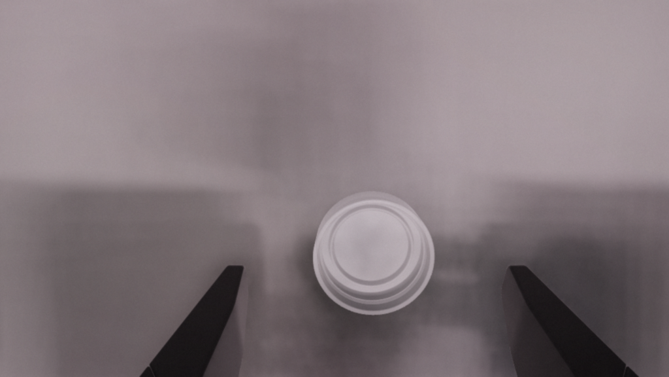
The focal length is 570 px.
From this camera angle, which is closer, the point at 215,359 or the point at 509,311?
the point at 215,359

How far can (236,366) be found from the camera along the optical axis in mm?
127

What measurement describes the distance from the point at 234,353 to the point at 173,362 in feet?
0.07

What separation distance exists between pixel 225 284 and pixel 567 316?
73 millimetres

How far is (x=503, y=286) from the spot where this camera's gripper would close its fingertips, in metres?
0.03

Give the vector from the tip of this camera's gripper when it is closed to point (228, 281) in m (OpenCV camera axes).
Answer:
(-0.034, -0.001, -0.011)

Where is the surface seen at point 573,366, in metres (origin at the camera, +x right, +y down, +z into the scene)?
(0.044, 0.033, 0.105)

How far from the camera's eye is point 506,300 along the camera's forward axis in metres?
0.14

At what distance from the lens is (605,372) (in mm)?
103

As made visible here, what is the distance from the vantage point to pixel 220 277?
12.9 centimetres

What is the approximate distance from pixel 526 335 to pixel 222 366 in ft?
0.21

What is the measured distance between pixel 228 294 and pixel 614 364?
0.254 ft

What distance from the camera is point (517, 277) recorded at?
129mm

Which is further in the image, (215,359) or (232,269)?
(232,269)

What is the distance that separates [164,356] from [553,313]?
0.256 feet

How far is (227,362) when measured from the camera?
0.389ft

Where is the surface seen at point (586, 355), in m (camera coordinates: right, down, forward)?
(0.047, 0.031, 0.107)

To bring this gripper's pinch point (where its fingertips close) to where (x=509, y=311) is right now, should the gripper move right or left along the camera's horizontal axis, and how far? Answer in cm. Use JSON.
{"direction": "right", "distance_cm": 3.1}

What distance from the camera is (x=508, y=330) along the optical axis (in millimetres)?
133

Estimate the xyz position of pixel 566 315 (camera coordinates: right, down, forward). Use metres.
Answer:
(0.048, 0.026, 0.117)

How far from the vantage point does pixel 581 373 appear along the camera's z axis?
0.10 m

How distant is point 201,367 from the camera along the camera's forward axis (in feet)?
0.34

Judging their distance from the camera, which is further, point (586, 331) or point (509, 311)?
point (509, 311)
